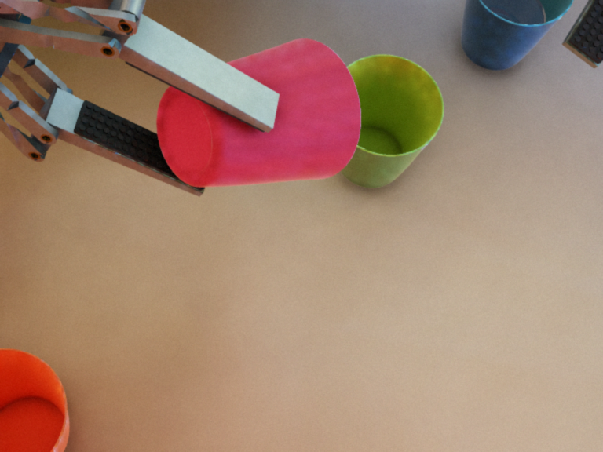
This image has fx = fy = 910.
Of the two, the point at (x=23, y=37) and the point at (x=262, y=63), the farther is the point at (x=262, y=63).
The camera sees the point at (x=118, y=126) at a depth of 46.3 cm.
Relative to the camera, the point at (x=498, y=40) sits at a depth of 67.4 cm.
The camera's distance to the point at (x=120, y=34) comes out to 38.7 cm.
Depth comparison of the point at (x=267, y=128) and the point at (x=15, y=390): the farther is the point at (x=15, y=390).
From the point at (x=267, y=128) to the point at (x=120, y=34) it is 8.1 cm.
